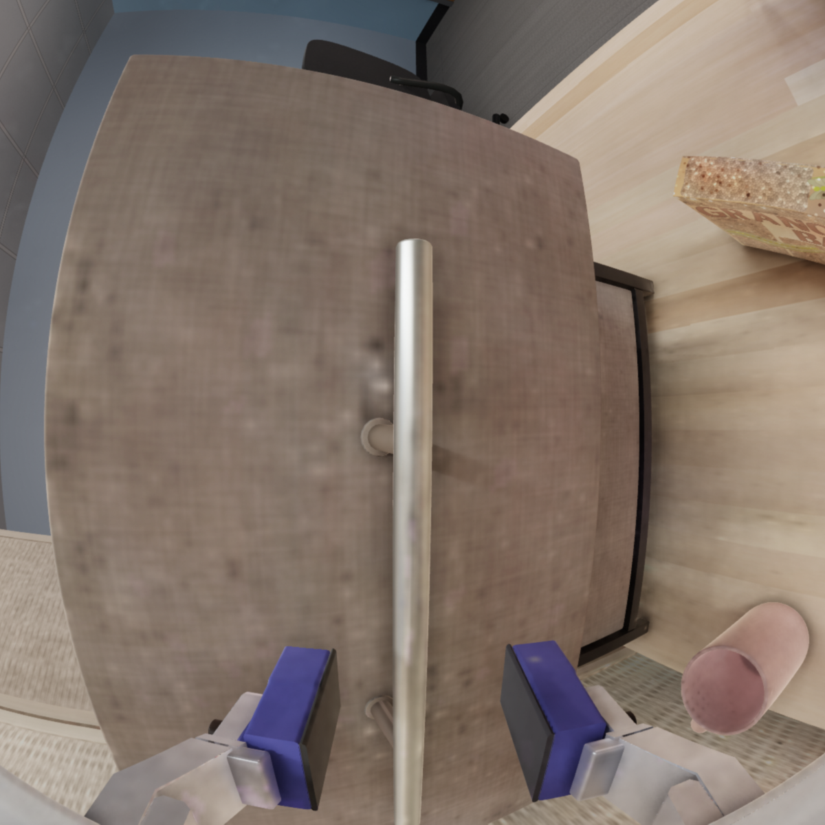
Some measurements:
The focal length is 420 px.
end effector approach distance the pink mug at (x=711, y=690): 14.0 cm.
end effector approach distance the spot at pixel (x=179, y=301): 1.3 cm.
end effector approach distance the spot at pixel (x=362, y=557): 3.4 cm.
end effector approach distance the spot at pixel (x=482, y=758): 5.5 cm.
the pink mug at (x=711, y=690) height off gripper centerline, wrist view: 16.7 cm down.
left-right and up-down from the gripper's centerline to the spot at pixel (x=362, y=557): 1.7 cm to the left, 2.0 cm up.
Tool tip up/down in camera frame to the spot at pixel (x=179, y=301): Up.
